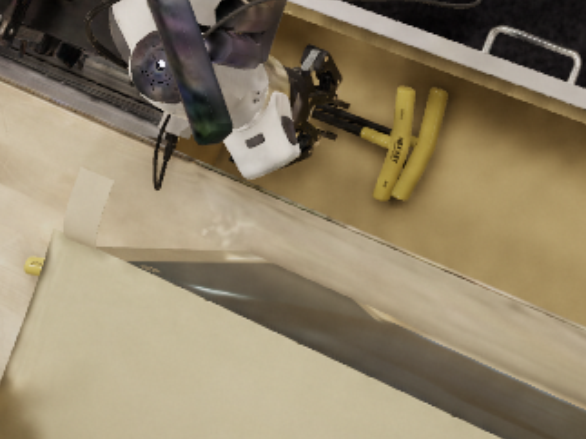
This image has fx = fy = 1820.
Which is farther away in this picture, the large hex key near (400, 189) or the point at (389, 407)?
A. the large hex key near (400, 189)
B. the point at (389, 407)
-> A. the large hex key near (400, 189)
Estimate depth: the point at (135, 434).
A. 1.4 feet
B. 5.2 feet
C. 2.1 feet
D. 3.3 feet
-> B. 5.2 feet
Work out how far the point at (291, 294) is from the camera's viewpoint.
A. 15.7 feet
B. 5.8 feet
C. 9.5 feet
-> B. 5.8 feet
Looking at this photo, what's the depth of the point at (312, 298)?
A. 1.2 feet
B. 5.8 feet
C. 2.7 feet
D. 0.5 feet
-> B. 5.8 feet
How far apart are the large hex key near (400, 189) and the point at (312, 298) in real space, point to point?
A. 2.9 feet
B. 1.9 feet
C. 0.9 feet
D. 1.3 feet
-> C. 0.9 feet
In three-dimensional space, how far apart are the point at (291, 294) and the point at (536, 213)?
A. 1.1 feet
B. 2.2 feet
C. 0.5 feet
-> A. 1.1 feet
